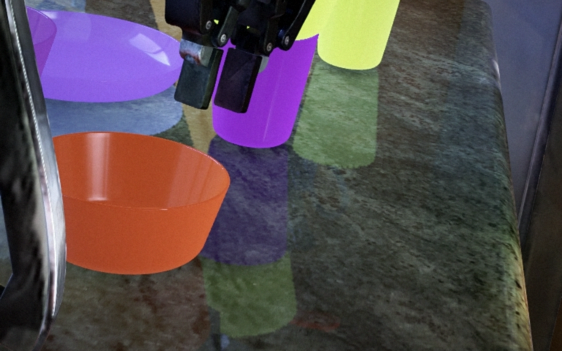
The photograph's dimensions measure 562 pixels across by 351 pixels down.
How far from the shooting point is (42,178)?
0.56 meters

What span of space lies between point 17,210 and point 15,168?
0.02m

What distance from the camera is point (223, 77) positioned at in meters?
0.85

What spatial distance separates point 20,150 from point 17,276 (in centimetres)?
5.5

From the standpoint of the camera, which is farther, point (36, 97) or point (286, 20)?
point (286, 20)

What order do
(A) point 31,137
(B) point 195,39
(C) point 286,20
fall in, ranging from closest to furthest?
1. (A) point 31,137
2. (B) point 195,39
3. (C) point 286,20

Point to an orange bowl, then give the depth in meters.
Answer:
(134, 191), 0.854 meters

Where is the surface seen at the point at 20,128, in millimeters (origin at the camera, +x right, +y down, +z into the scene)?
(-102, -19, 545)

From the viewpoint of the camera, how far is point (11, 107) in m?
0.54

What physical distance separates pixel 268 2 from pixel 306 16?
40 mm

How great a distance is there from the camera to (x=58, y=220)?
0.57 metres

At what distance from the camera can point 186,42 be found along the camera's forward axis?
0.80 m

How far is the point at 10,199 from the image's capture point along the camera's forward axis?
55.6 cm

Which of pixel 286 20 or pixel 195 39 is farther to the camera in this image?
pixel 286 20

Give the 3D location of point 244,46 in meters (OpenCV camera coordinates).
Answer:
(-0.022, -0.079, 0.851)

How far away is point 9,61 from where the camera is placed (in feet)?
1.76

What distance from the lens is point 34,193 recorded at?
554 mm

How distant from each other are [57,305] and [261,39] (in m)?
0.30
